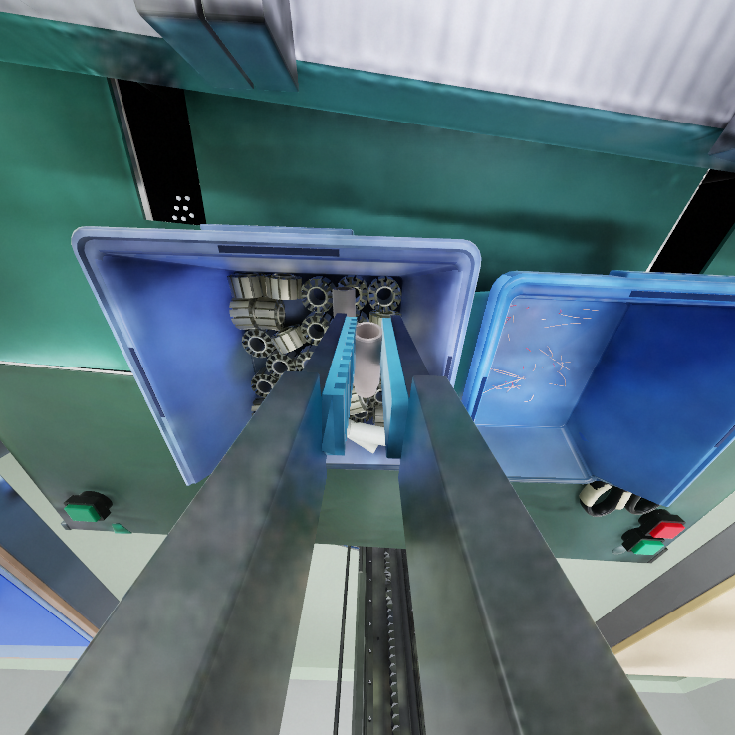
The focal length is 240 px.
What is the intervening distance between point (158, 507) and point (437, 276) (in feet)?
1.017

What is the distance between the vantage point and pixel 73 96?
100mm

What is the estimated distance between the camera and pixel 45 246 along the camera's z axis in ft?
0.417

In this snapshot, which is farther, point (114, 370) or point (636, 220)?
point (114, 370)

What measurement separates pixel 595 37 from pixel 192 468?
0.666ft

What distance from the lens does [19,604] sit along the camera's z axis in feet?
1.341

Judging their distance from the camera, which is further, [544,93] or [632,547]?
[632,547]

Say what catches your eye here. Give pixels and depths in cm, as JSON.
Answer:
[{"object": "white sleeve", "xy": [370, 437], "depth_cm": 14.6}, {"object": "loose core", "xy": [276, 289], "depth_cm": 11.6}]

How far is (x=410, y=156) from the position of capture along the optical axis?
10.6cm

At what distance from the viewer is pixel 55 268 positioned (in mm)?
132

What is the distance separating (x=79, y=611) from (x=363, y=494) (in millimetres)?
641

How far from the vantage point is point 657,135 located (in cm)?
7.1

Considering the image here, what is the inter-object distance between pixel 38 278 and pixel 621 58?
259mm

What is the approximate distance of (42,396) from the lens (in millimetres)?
173

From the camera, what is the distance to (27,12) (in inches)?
2.29

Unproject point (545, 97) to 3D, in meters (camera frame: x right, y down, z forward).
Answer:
(0.049, -0.073, 0.062)

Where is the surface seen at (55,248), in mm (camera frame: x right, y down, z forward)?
(-162, -62, 127)

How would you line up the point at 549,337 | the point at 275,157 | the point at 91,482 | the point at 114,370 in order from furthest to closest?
the point at 91,482, the point at 114,370, the point at 549,337, the point at 275,157
